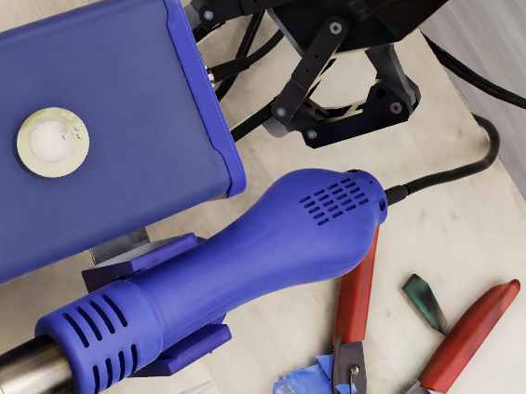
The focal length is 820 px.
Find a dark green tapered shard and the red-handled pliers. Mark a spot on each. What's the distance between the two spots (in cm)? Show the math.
Dark green tapered shard: pixel (420, 293), depth ≈ 49.8 cm
Red-handled pliers: pixel (451, 349), depth ≈ 49.1 cm
Difference across the image ≈ 3.6 cm
Depth difference = 49.8 − 49.1 = 0.7 cm
Distance = √(difference across the image² + depth difference²) = √(3.6² + 0.7²) = 3.7 cm
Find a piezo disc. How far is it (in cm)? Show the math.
Location: (45, 153)
Edge pixels: (16, 142), (89, 142)
Size in pixels = 89 − 16 = 73 px
Actual size ≈ 2.7 cm
Distance from the camera = focal length × actual size / size in pixels = 820 × 2.7 / 73 = 30.3 cm
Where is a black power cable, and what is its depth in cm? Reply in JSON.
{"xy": [431, 181], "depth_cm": 44.6}
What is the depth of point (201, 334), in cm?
35.5
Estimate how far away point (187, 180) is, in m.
0.336
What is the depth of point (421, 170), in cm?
51.5
